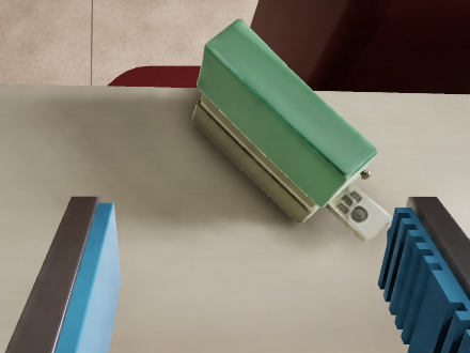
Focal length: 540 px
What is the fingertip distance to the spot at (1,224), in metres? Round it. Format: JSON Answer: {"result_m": 0.11}
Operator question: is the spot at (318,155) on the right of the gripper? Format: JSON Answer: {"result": true}
